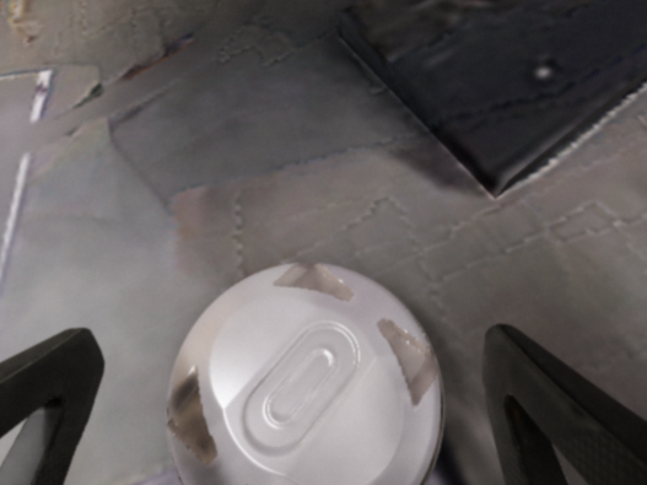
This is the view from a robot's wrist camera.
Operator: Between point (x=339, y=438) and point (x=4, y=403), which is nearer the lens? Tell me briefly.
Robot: Point (x=4, y=403), by the look of it.
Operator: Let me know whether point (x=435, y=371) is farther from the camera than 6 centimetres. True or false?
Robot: true
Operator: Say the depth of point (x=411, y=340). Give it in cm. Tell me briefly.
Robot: Around 11.2 centimetres.
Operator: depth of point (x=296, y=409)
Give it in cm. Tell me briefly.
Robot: 9.8 centimetres from the camera.
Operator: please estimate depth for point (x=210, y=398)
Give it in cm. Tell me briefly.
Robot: That's 10.1 centimetres.
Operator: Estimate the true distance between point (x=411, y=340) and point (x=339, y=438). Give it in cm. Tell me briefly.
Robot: Roughly 3.4 centimetres in a straight line.
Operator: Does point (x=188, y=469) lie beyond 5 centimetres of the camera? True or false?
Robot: true
